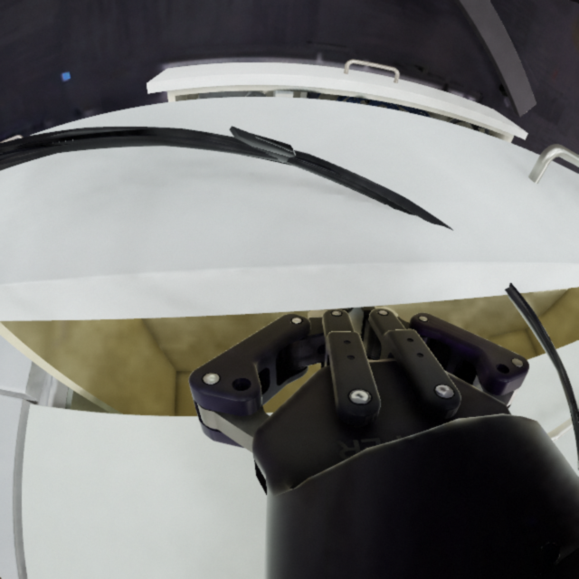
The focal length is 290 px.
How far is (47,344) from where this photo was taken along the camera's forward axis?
120mm

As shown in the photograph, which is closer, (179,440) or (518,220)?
(518,220)

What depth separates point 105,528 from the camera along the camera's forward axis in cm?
9.7

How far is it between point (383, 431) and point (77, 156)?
6.14 inches

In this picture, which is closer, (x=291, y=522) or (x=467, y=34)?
(x=291, y=522)

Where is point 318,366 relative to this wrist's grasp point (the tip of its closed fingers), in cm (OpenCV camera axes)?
(1.2, 10.8, 24.2)

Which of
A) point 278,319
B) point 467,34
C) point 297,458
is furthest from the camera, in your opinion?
point 467,34

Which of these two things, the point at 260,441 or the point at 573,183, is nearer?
the point at 260,441

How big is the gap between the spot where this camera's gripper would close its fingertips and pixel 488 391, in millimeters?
103

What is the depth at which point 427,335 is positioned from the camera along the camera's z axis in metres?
0.12

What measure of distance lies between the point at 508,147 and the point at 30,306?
290 millimetres

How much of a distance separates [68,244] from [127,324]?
0.656ft

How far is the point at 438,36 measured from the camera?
0.46m

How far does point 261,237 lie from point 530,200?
139mm

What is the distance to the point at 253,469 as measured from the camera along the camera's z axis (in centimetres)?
13.1

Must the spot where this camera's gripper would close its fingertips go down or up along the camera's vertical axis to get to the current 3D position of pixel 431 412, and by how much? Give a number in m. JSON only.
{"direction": "down", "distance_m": 0.029}

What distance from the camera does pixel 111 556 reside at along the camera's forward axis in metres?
0.09

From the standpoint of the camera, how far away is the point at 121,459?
0.12 meters

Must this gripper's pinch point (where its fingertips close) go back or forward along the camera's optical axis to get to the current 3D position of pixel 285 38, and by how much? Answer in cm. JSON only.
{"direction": "forward", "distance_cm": 30.4}

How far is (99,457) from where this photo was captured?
122 mm

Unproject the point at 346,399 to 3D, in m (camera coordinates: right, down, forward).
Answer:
(0.015, 0.029, 0.072)

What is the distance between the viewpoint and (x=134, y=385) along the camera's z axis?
0.778 feet

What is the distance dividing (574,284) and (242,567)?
0.714 ft

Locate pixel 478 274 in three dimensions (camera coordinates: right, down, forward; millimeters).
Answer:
(57, -5, 76)

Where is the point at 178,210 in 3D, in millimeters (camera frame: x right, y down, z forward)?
(-30, -22, 74)

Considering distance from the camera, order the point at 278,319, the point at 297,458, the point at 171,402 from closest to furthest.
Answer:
the point at 297,458 → the point at 278,319 → the point at 171,402

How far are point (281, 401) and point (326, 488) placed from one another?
1.184ft
